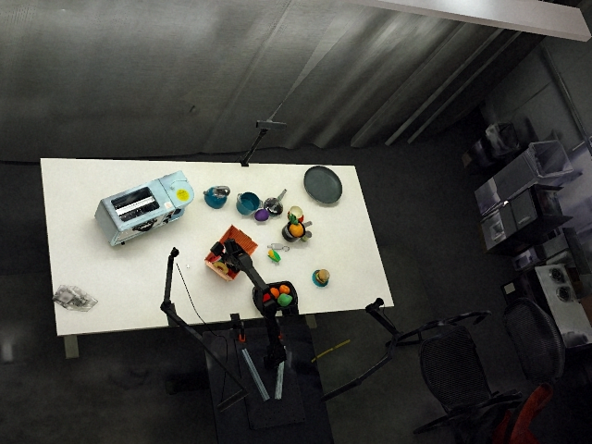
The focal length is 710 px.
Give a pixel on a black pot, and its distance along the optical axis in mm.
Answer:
(286, 234), 3845 mm

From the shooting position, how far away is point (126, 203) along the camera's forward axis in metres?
3.524

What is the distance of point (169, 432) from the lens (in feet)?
12.934

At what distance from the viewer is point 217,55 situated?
379.2 centimetres

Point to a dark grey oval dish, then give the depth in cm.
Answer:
[320,185], 416.3 cm

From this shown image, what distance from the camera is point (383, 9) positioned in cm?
389.0

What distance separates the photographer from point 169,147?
180.06 inches

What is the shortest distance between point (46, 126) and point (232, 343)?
1619mm

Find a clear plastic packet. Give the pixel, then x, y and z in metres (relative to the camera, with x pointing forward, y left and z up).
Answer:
(76, 302), at (3.256, 1.015, -0.369)

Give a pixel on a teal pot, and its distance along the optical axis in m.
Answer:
(250, 199), 3.899 m

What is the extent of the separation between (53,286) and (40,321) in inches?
30.32

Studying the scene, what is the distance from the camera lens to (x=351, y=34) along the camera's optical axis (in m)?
4.011

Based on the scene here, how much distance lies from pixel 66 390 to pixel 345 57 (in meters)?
2.483

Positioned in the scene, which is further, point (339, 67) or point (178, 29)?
point (339, 67)

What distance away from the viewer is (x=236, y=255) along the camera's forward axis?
3407 millimetres

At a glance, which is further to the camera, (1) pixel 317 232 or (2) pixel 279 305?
(1) pixel 317 232

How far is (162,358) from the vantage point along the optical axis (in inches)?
161.74

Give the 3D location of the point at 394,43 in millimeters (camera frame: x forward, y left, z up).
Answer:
(4260, -595, 1081)

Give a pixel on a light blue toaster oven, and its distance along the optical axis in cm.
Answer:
[151, 207], 353.2 cm

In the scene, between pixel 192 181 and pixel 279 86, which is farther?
pixel 279 86

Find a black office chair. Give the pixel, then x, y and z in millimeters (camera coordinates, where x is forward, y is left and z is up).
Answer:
[458, 386], at (4325, -996, -1007)

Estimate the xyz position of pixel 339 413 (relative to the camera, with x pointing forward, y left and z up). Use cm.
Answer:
(443.3, -27.0, -120.1)

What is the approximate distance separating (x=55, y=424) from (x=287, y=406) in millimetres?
1247
